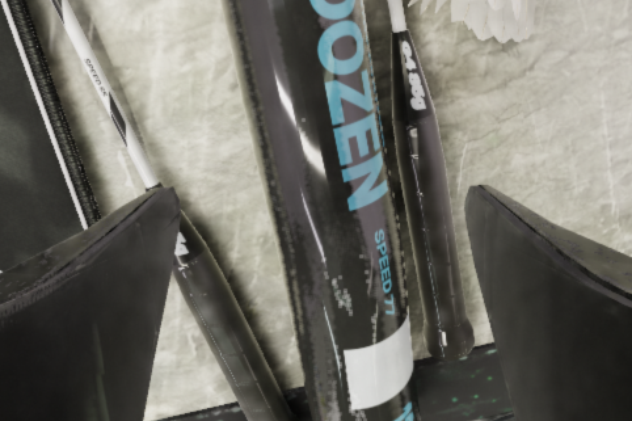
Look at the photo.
Does the badminton racket at (194, 276) appear on the left or right relative to the tool tip? Answer: left
Need depth of the spot at (359, 226) from the camera. (in millimeters) Just the number. Answer: 246
How much further along its pointing direction must the tool tip go to reach the level of the badminton racket at (194, 276), in millimeters? Just the number. Answer: 43
I need to know whether the black shuttlecock tube at (323, 240) is less than 53 millimeters from the hand's fingertips. Yes or no? Answer: No
How far left or right should I steer the arm to line up with the spot at (359, 226), in millimeters? Just the number. Positive means right. Answer: 17
